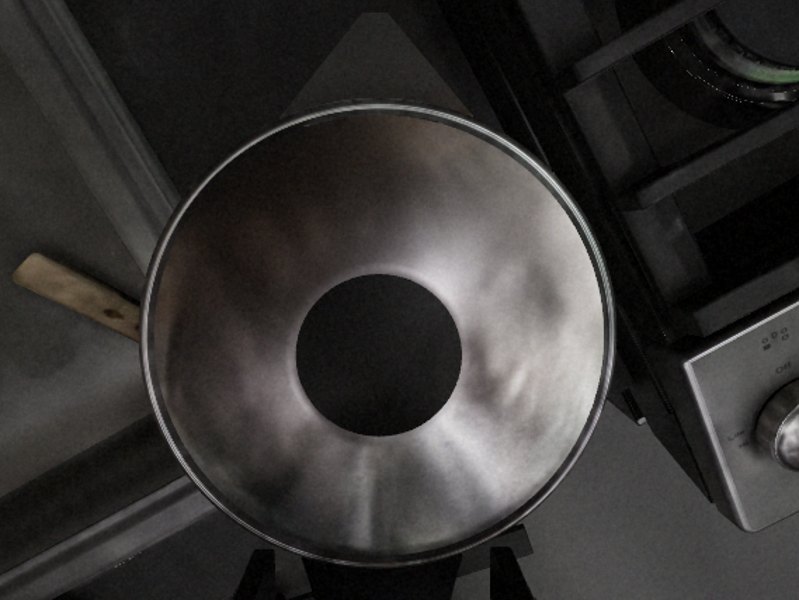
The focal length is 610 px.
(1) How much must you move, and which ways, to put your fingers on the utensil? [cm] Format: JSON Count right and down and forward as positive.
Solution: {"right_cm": -22.3, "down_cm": -6.0, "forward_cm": 28.8}
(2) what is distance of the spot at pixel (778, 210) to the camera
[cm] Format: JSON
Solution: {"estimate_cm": 30.5}
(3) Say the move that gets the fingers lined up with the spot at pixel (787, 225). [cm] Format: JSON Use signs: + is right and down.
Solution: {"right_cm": 19.6, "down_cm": -11.4}
